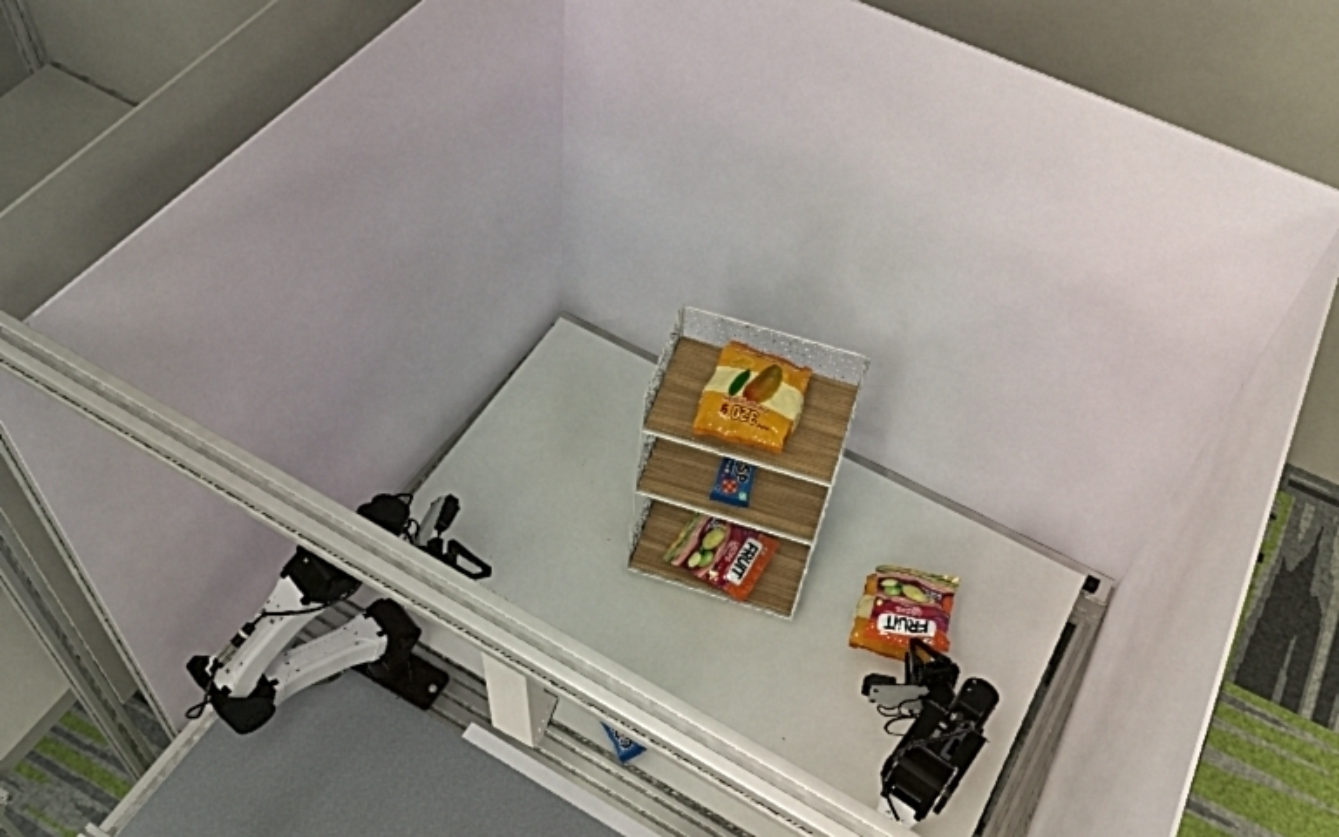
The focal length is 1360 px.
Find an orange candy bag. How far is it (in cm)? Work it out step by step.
Position in the image: (750, 408)
Endpoints: (706, 384), (800, 415)
Size in the image = √((800 - 706)² + (415 - 384)²) = 99 px
Actual size ≈ 14.7 cm
Depth = focal length · actual size / size in the image = 1360 · 14.7 / 99 = 201.9 cm
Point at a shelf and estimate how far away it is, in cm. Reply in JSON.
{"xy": [656, 527], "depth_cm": 240.1}
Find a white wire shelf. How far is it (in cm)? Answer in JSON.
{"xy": [780, 469], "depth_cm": 201.3}
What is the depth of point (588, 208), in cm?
244.8
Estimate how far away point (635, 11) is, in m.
2.061
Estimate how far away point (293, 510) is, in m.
1.239
